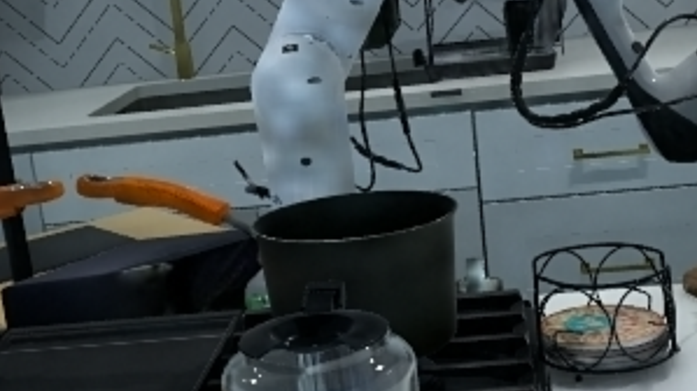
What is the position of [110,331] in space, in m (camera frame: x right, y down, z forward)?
(-0.222, 0.127, 1.198)

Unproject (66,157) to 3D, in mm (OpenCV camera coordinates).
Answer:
(-585, -79, 2679)

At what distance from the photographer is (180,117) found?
2.622m

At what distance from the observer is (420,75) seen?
309.9 cm

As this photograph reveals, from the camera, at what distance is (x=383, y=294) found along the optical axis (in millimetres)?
982

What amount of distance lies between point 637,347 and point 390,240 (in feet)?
0.704

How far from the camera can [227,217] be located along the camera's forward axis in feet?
3.563

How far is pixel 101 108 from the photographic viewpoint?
9.418 ft

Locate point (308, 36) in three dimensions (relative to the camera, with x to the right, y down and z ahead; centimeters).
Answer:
(-4.8, -19.4, 158.6)

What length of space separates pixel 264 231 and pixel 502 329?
223 millimetres

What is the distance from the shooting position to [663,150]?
1427 millimetres

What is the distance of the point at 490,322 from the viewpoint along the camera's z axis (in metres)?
1.108

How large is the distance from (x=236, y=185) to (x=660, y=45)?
96.3 cm

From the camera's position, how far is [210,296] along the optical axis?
1739 mm

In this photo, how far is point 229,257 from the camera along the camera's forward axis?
1751 millimetres
